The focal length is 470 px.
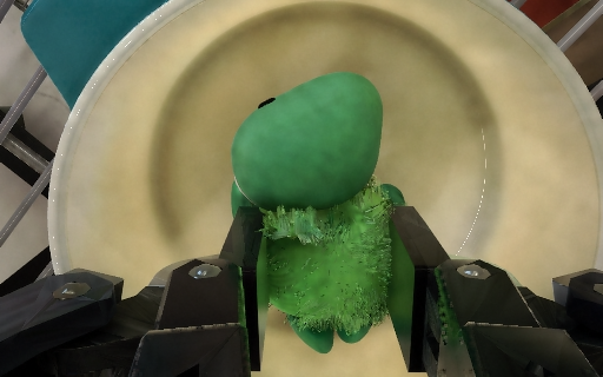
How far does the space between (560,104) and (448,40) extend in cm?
4.3

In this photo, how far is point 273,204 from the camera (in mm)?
104

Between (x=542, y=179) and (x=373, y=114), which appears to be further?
(x=542, y=179)

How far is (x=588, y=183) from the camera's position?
0.104 m

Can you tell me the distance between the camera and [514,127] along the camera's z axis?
0.441ft

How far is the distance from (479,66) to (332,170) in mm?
63

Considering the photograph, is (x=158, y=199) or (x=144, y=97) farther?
(x=158, y=199)

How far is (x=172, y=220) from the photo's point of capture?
0.537 ft

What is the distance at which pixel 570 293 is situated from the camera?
69mm

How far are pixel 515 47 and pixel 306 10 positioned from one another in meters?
0.065

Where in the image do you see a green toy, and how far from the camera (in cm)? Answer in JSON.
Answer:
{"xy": [333, 147], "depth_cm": 9.5}

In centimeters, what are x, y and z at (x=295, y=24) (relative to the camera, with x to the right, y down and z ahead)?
(-0.2, -5.0, 14.4)

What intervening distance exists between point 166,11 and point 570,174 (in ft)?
0.318

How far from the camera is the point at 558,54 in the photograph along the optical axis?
0.090 meters

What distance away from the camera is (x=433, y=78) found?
0.148 m

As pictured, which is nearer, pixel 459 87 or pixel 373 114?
pixel 373 114

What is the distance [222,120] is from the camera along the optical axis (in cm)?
15.3

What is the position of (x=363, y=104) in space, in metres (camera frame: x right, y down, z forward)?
(0.013, -0.018, 0.099)
